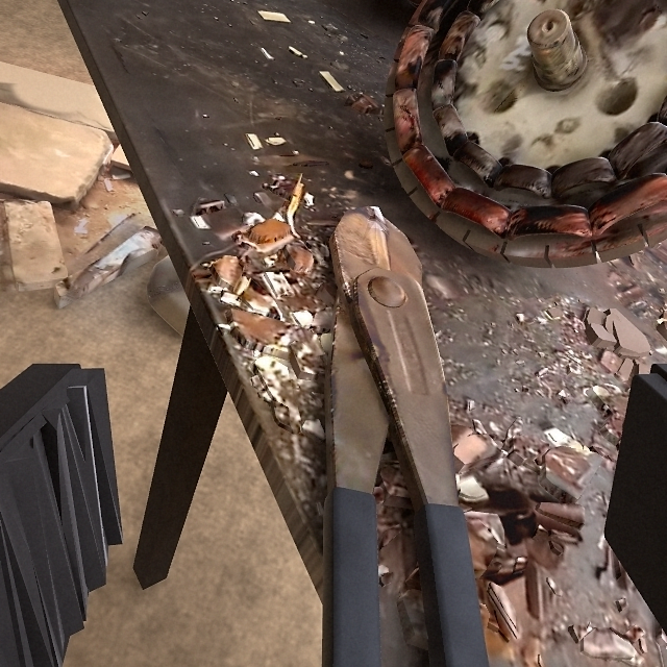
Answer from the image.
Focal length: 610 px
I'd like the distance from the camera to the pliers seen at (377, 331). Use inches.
7.9

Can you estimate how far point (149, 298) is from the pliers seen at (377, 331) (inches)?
47.5

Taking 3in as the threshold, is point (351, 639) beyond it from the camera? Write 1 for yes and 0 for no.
1

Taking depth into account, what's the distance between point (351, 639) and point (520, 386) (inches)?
4.9

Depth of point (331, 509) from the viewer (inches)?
6.2

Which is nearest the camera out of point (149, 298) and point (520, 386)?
point (520, 386)

